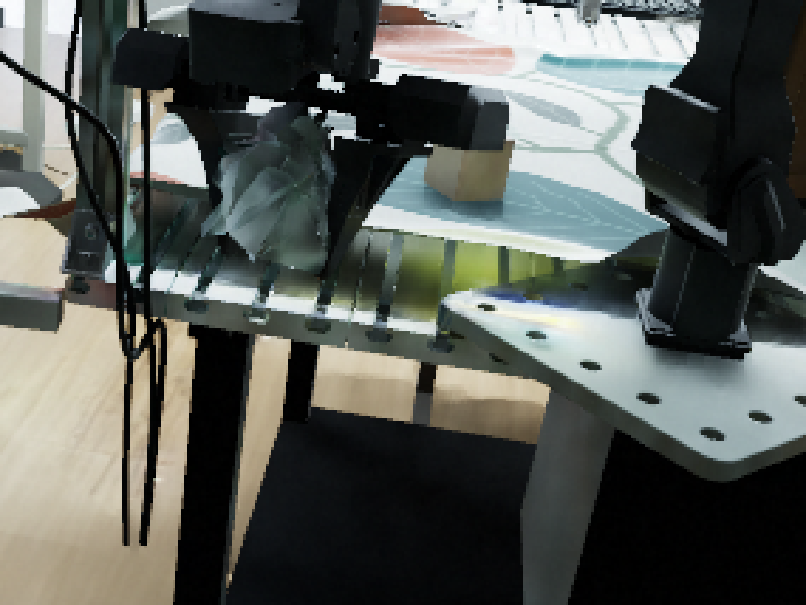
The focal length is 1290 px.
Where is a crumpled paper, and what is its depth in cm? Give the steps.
Pixel: (275, 199)
Endpoints: (260, 259), (295, 101)
Apparent span = √((295 - 260)² + (259 - 101)²) = 162 px
True span ≈ 7.6 cm
Distance from the camera = focal length · true span / apparent span = 1290 · 7.6 / 162 = 60.5 cm
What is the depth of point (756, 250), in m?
0.739
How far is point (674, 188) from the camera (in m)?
0.744
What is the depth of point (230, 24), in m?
0.529
